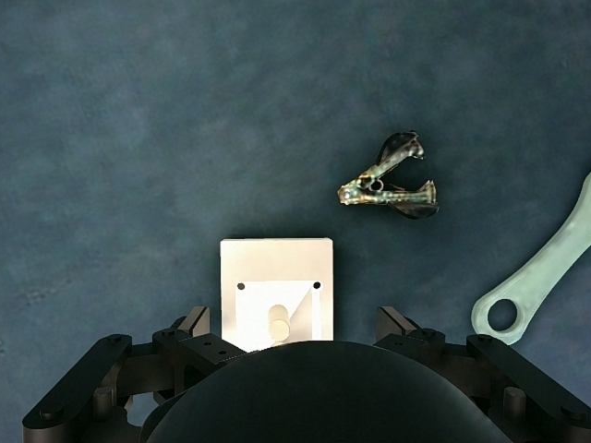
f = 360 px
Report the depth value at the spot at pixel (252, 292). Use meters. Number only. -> 0.19
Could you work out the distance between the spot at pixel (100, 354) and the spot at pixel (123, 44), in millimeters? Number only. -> 161
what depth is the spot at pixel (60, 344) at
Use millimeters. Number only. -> 196
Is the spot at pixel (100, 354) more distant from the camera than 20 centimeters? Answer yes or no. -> No.
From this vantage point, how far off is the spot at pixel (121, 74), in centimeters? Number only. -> 19
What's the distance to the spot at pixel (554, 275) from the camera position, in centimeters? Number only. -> 21
